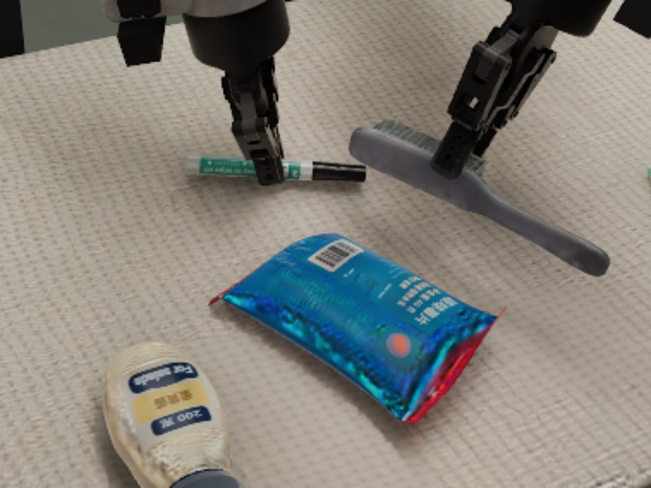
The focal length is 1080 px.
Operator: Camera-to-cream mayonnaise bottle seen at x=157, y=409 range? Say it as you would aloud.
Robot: six hundred fifty-six millimetres
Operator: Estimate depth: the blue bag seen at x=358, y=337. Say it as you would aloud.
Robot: seven hundred thirty-three millimetres
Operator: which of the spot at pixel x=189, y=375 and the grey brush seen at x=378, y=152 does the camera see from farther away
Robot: the grey brush seen at x=378, y=152
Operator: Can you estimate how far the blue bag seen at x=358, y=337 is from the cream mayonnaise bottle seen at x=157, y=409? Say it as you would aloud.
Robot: one hundred fifty-two millimetres
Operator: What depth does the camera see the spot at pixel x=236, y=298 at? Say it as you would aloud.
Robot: seven hundred sixty-seven millimetres
